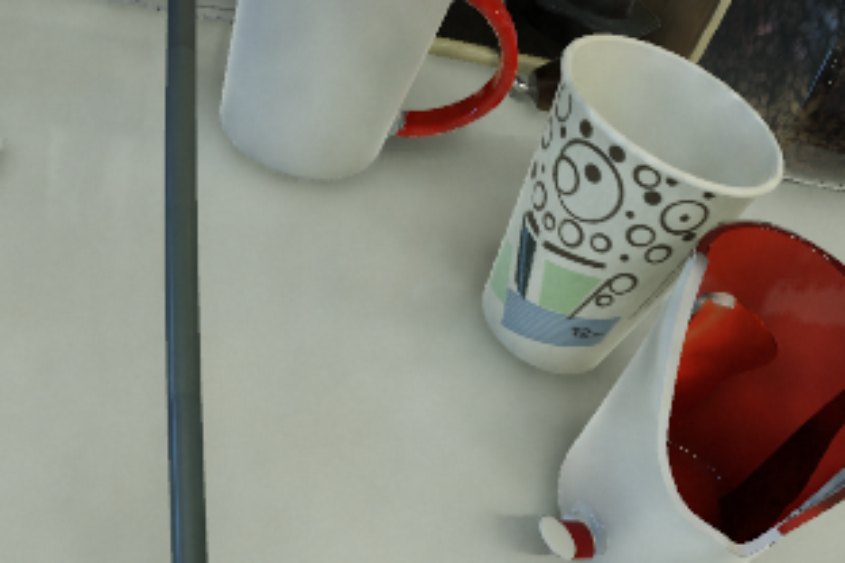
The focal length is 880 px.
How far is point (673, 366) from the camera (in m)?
0.240
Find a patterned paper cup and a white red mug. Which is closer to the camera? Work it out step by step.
Patterned paper cup: at (640, 223), depth: about 27.9 cm
White red mug: at (348, 60), depth: about 34.2 cm
Depths: 27.9 < 34.2
Closer to the camera: patterned paper cup
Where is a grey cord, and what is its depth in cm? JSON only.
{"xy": [185, 296], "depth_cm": 20.3}
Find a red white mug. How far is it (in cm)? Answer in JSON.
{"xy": [670, 545], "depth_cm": 24.7}
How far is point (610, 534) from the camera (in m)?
0.262
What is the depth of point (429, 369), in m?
0.325
